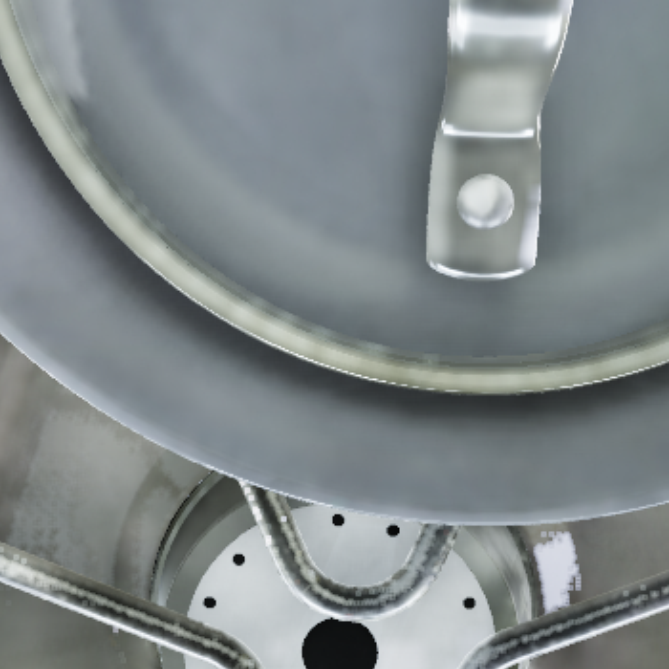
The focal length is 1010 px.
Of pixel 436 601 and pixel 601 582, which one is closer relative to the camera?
pixel 436 601

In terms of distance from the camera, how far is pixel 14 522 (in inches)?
10.43

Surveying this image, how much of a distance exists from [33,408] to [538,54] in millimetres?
172

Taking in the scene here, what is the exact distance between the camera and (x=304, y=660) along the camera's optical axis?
9.35 inches

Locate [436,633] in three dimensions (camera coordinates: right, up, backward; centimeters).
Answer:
(2.4, -7.0, -23.4)

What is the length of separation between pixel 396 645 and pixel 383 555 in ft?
0.074

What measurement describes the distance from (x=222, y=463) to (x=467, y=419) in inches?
1.73

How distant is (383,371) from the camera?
0.167 m

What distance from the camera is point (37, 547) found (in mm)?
265

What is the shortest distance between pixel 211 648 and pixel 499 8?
0.457 ft

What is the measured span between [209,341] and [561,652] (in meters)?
0.140

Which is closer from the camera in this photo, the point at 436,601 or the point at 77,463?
the point at 436,601

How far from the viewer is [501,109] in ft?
0.477

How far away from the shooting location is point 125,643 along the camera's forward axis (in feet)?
0.867

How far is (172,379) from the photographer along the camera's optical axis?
0.536 ft

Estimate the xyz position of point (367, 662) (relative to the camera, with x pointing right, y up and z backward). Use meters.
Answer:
(0.008, -0.077, -0.237)

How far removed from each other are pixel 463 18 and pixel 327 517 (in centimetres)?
13.3

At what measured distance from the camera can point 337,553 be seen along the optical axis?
0.232 metres

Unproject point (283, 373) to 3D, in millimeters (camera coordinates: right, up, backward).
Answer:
(-9, -7, -175)

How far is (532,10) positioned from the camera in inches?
4.93
